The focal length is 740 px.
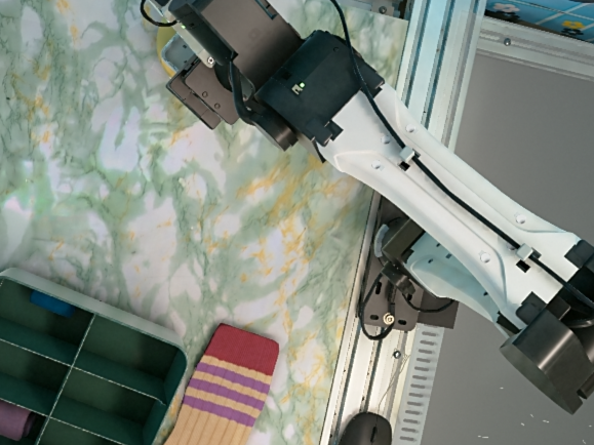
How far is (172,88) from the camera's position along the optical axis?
26.16 inches

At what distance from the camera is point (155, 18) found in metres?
0.816

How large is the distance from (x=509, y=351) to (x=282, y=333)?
42.6 cm

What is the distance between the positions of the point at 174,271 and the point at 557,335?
506mm

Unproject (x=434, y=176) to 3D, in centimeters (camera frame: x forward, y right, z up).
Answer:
(47.3, 8.8, 3.0)

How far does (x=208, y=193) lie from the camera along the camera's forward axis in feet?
2.792

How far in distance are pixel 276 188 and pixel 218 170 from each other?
0.234 feet

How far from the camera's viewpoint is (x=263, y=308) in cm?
87.9

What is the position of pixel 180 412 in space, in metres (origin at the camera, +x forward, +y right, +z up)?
(0.870, -0.135, -0.218)

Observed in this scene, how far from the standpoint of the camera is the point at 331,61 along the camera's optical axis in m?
0.504

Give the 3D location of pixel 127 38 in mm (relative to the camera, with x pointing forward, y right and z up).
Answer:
(813, -190, 207)

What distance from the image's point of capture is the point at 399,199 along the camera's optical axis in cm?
49.0

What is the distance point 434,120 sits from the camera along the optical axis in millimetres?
888

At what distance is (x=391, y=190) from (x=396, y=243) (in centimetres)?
27.5

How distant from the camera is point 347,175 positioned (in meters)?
0.878

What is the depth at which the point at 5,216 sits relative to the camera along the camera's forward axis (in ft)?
2.672

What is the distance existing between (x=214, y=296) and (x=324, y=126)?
1.368 feet
